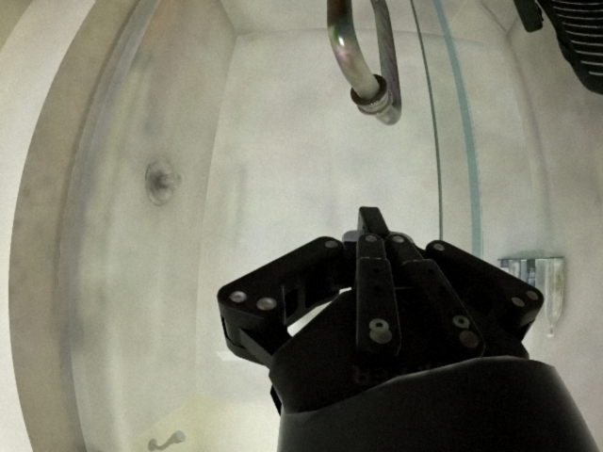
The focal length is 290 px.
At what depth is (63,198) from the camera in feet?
1.689

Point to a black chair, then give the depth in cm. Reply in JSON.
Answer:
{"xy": [530, 21], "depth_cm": 40.4}

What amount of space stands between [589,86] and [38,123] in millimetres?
1203

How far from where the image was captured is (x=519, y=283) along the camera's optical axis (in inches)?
3.61

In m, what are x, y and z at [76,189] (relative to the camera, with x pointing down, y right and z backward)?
(-0.087, -0.542, -0.551)

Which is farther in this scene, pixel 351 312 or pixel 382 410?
pixel 351 312

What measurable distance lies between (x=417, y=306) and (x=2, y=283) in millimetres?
720

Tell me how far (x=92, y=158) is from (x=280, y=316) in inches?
30.07

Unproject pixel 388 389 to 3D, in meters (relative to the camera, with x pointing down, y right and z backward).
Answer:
(0.026, 0.014, -0.040)

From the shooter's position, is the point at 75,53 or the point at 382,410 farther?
the point at 75,53

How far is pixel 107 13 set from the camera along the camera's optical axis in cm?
51.7

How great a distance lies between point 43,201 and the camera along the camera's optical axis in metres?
0.457

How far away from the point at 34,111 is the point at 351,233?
72.8 centimetres

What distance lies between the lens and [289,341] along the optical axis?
78 mm

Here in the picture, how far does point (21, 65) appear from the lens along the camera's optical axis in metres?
0.491

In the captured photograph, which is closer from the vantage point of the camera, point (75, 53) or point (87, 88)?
point (75, 53)

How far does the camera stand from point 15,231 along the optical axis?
1.256 feet

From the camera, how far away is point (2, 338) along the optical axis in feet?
1.143
